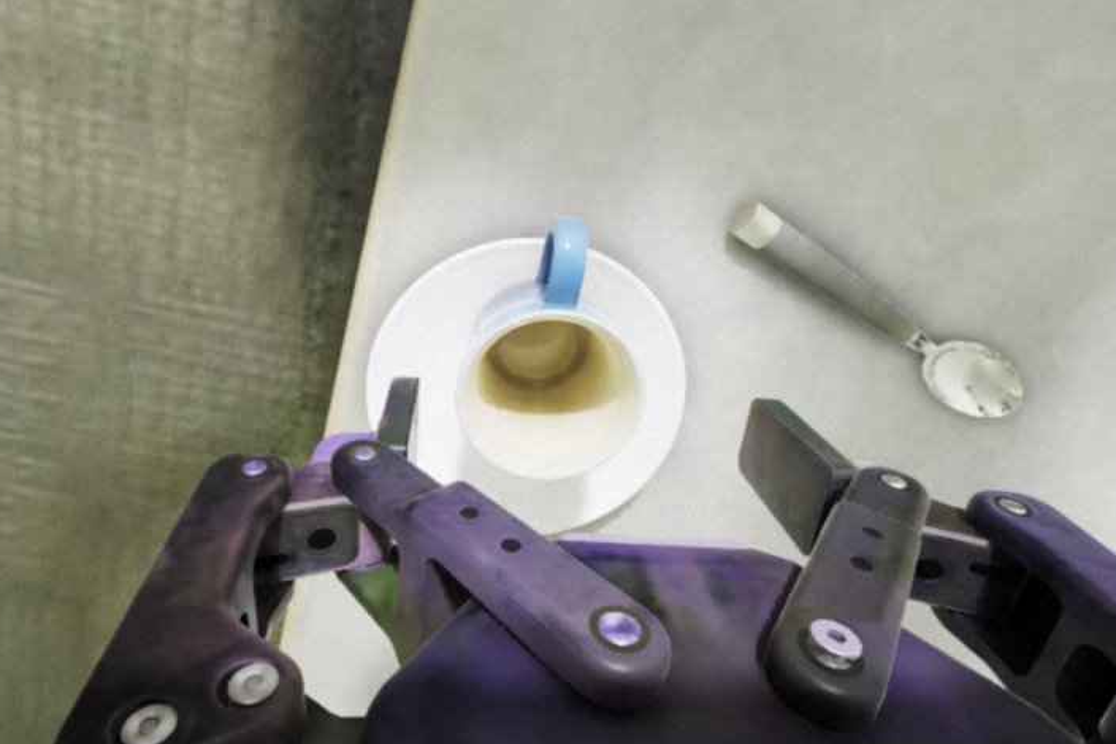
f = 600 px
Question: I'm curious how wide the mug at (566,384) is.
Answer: 5.5 cm

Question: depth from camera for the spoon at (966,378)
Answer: 28.3 cm

